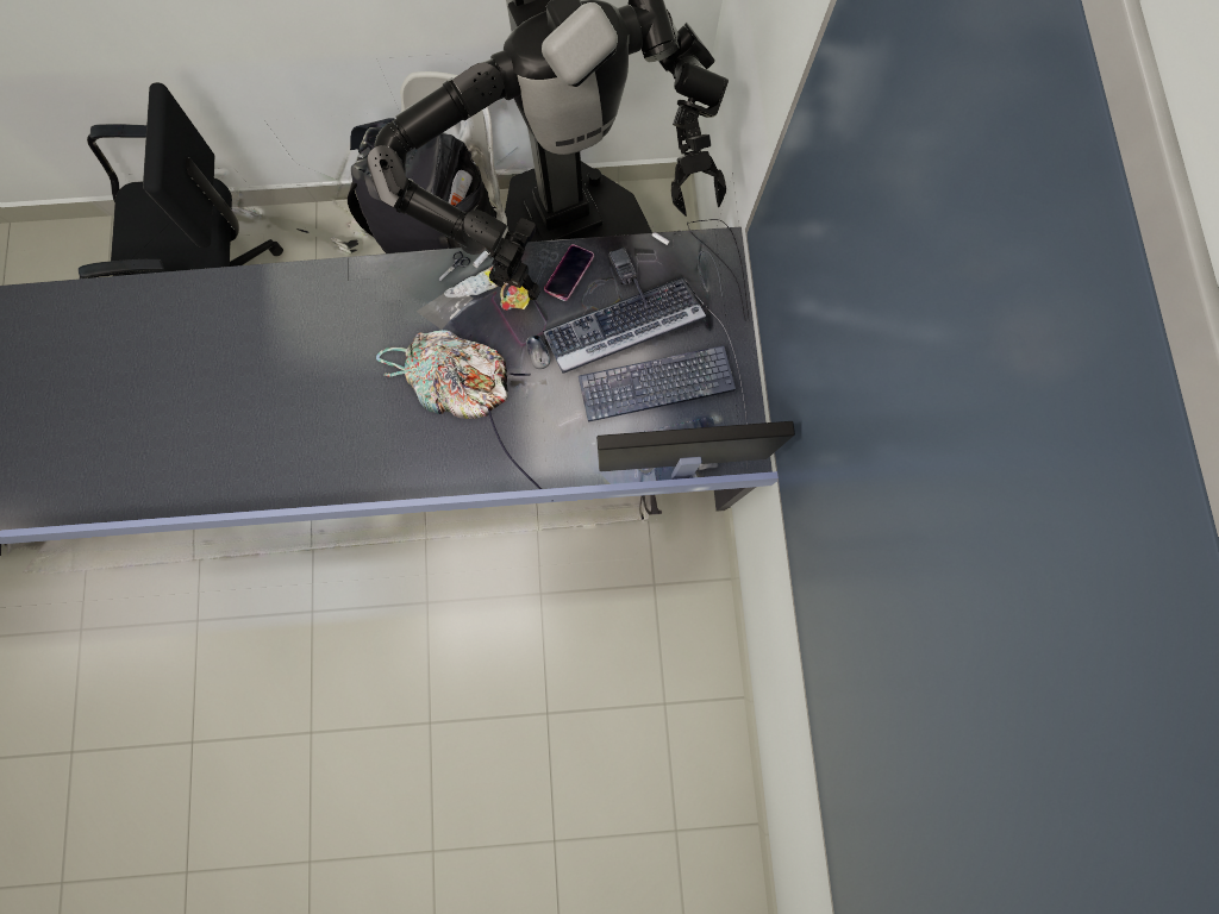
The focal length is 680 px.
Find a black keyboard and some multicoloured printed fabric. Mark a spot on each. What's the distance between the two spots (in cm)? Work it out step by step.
Black keyboard: at (694, 370), depth: about 201.4 cm
Multicoloured printed fabric: at (456, 368), depth: about 195.5 cm
Offset across the image: about 68.8 cm
Depth offset = 201.4 - 195.5 = 5.9 cm
Straight-line distance = sqrt(offset across the image^2 + depth offset^2) = sqrt(68.8^2 + 5.9^2) = 69.1 cm
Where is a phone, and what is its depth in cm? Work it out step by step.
Position in the image: (557, 283)
Opposite edges: (554, 296), (583, 248)
Size in the image = sqrt((583 - 554)^2 + (296 - 248)^2) = 56 px
True size: about 18.0 cm
Depth = focal length * true size / size in the image = 680 * 18.0 / 56 = 218.6 cm
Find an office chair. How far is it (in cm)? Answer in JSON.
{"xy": [151, 233], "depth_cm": 249.1}
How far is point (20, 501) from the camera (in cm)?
195.6
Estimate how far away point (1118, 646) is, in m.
0.658
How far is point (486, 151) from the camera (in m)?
2.322
